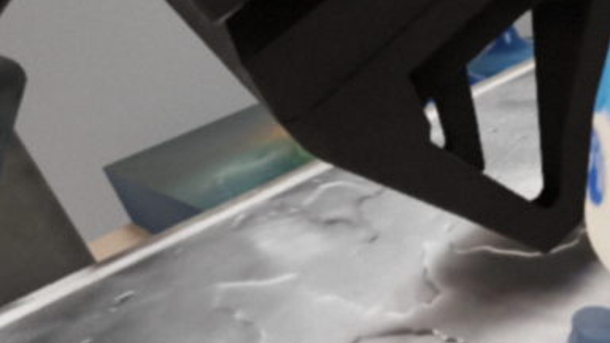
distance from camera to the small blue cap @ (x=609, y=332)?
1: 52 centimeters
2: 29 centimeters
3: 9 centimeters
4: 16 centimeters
4
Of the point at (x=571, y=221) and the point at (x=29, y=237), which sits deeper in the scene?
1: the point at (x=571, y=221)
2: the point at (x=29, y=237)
2
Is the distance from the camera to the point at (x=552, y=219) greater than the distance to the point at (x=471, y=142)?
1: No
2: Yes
1
